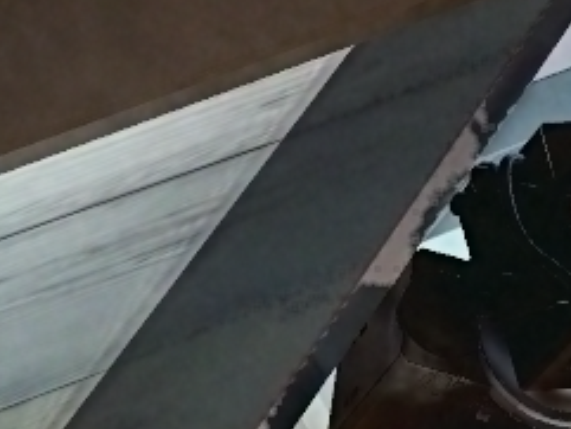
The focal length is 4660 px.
farther target (the surface at (15, 150), the surface at (560, 133))	The surface at (560, 133)
the surface at (403, 316) vs the surface at (278, 27) farther	The surface at (403, 316)
camera depth of the surface at (543, 264)	94.3 cm
Distance (the surface at (560, 133), the surface at (15, 150))	24.5 cm
the surface at (527, 418) distance to camera	98.5 cm
est. distance the surface at (543, 264) to the surface at (527, 418)	5.4 cm
